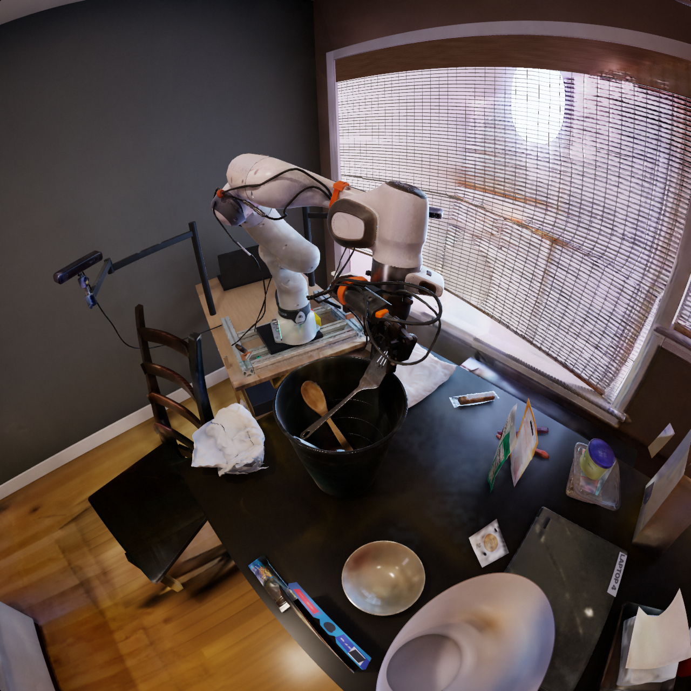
the black chair near 144,518 camera distance - 97.0 centimeters
camera proximity the metal spatula near 369,376 vs the blue snack box near 335,634 - The blue snack box
3D dist the blue snack box near 335,634 to the light bowl near 393,564 - 24.5 centimeters
